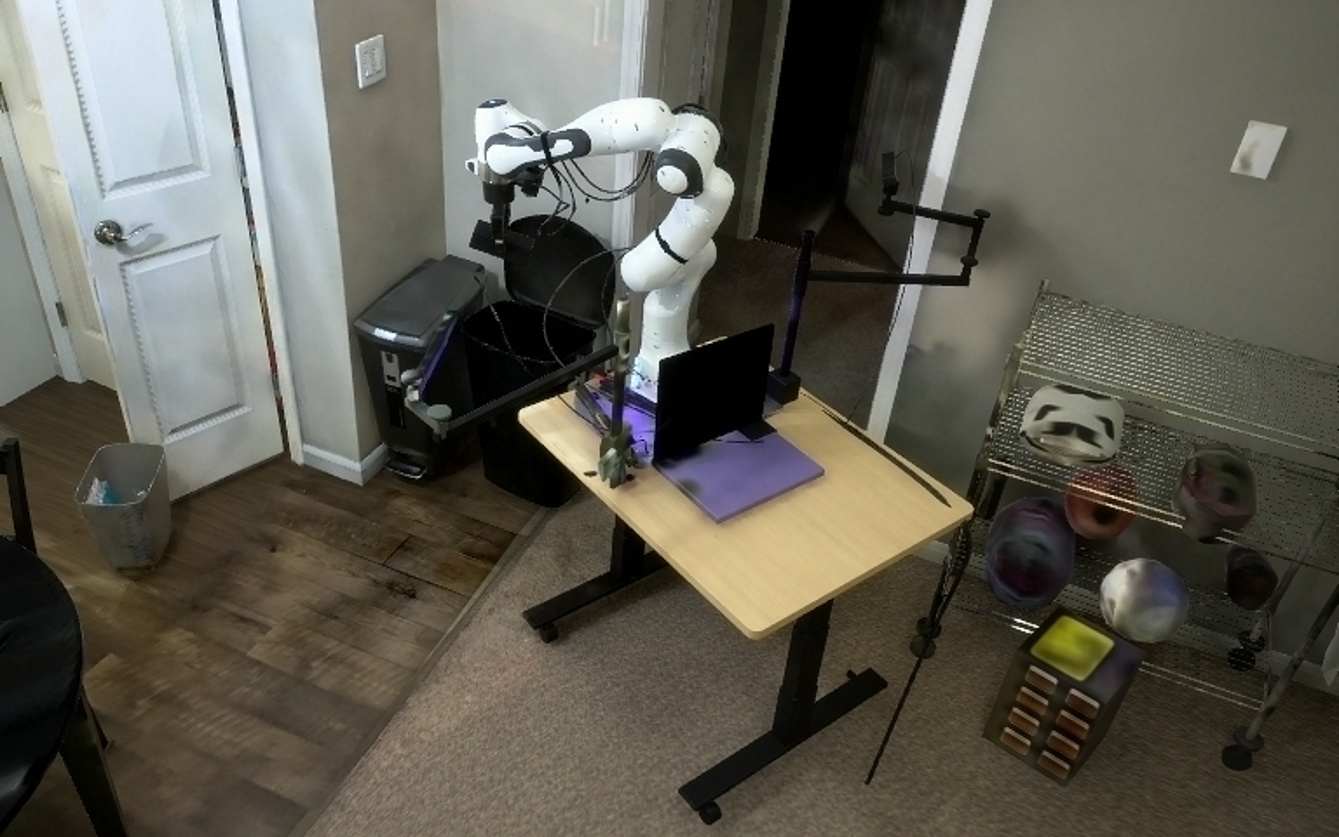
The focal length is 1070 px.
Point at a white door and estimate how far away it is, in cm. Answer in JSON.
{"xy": [163, 108], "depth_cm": 277.7}
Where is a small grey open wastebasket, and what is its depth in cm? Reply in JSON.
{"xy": [136, 523], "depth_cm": 297.1}
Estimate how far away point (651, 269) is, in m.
2.442
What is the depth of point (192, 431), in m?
3.279
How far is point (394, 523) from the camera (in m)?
3.382
